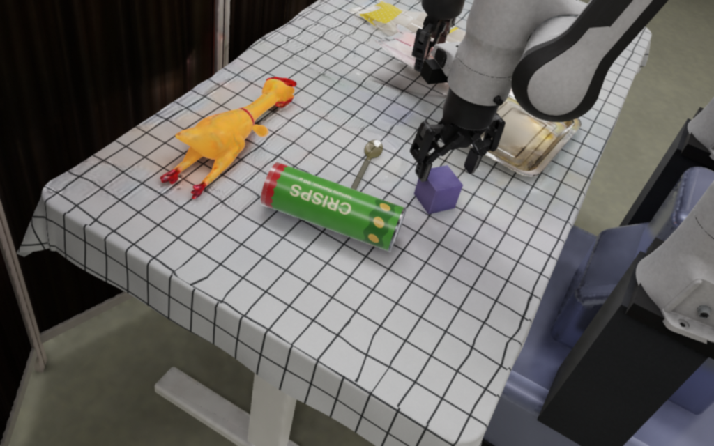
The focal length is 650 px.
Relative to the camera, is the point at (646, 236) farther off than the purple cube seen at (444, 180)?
Yes
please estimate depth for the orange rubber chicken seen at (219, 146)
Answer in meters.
~1.011 metres
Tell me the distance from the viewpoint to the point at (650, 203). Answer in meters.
~1.407 metres
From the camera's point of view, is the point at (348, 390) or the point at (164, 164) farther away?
The point at (164, 164)
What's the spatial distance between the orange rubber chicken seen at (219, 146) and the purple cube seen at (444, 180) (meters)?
~0.356 metres
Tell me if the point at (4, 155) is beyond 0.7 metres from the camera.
Yes
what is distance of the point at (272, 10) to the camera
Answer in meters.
~1.850 metres
